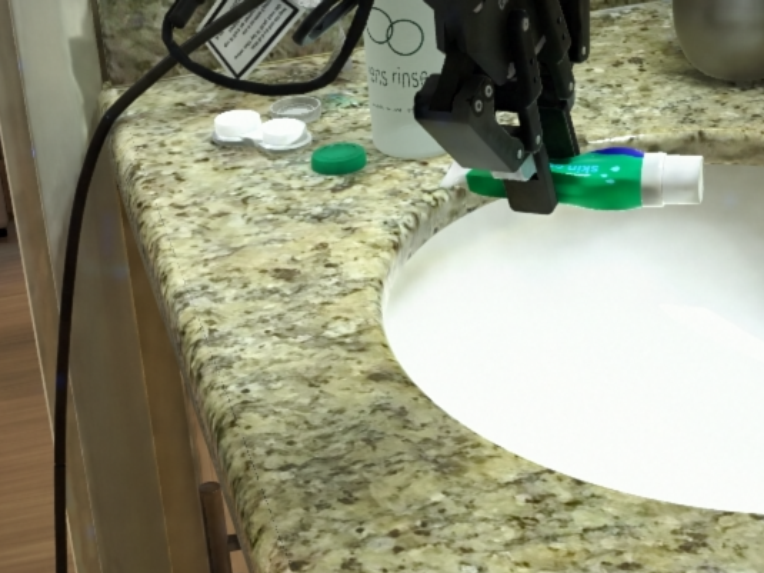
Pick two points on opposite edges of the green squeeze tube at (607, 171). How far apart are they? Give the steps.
Actual span ≈ 2.9 cm
Edge pixels: (607, 148), (607, 210)
Span in pixels = 210 - 148 = 62 px
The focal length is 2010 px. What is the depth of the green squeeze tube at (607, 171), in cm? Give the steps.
Depth = focal length * actual span / span in pixels = 2010 * 2.9 / 62 = 94.0 cm
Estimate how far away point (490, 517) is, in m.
0.830
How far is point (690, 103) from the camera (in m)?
1.225
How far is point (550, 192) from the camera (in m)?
0.901
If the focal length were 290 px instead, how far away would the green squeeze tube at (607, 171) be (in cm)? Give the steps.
Depth = focal length * actual span / span in pixels = 290 * 2.9 / 62 = 13.6 cm
